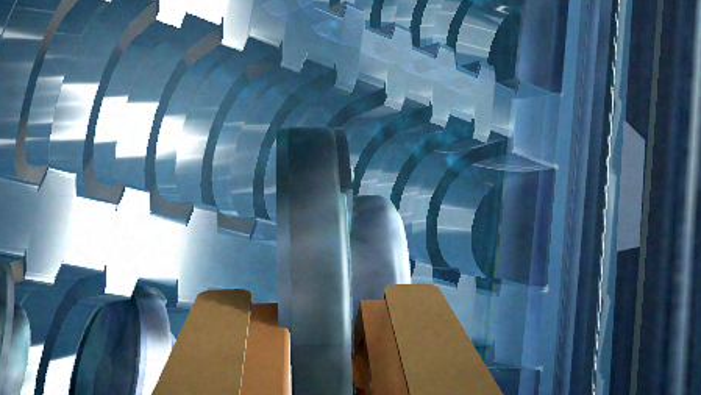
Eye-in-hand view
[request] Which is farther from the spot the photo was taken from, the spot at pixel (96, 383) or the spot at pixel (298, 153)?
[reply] the spot at pixel (96, 383)
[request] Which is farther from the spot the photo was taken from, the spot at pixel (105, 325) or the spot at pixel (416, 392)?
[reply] the spot at pixel (105, 325)
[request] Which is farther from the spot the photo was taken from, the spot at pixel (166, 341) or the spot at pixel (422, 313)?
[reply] the spot at pixel (166, 341)
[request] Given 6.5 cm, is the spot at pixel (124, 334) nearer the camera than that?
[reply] no
